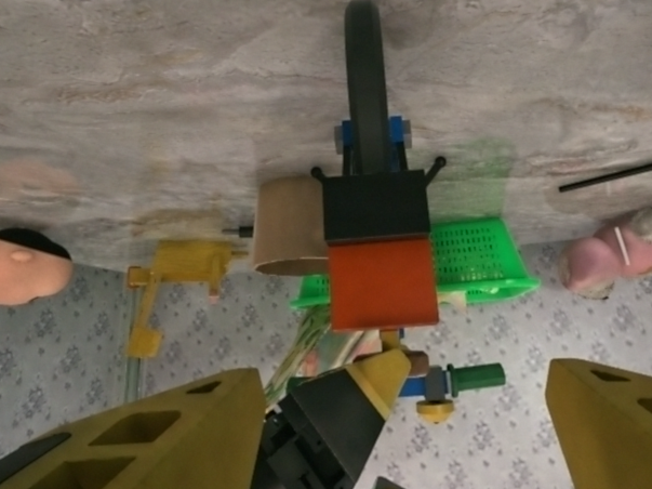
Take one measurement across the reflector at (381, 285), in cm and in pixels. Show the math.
Actual size ≈ 3.4 cm
Edges: (329, 289), (435, 281)
Size in pixels = √((435 - 329)² + (289 - 281)²) = 106 px
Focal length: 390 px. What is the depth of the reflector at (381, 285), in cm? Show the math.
Distance = focal length × actual size / size in pixels = 390 × 3.4 / 106 = 12.5 cm
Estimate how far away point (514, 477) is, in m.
0.70
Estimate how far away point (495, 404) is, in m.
0.73
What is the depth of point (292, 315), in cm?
82.8
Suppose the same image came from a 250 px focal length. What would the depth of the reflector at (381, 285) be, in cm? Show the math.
Distance = focal length × actual size / size in pixels = 250 × 3.4 / 106 = 8.0 cm
